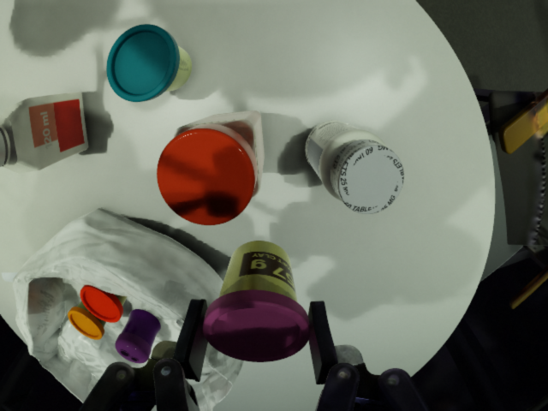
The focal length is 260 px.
* **the spot at (92, 92) z distance from camera:** 0.180 meters
* **3D dist the purple container at (139, 330) to the spot at (227, 152):** 0.269 meters
* **which nearer the purple container at (139, 330) vs the spot at (172, 308):** The spot at (172, 308)
* **distance camera to the spot at (243, 11):** 0.160 meters
* **the spot at (3, 122) depth (from camera):** 0.104 meters
* **the spot at (227, 152) distance from lens:** 0.100 meters
* **the spot at (172, 308) ↔ the spot at (243, 11) distance:** 0.235 meters
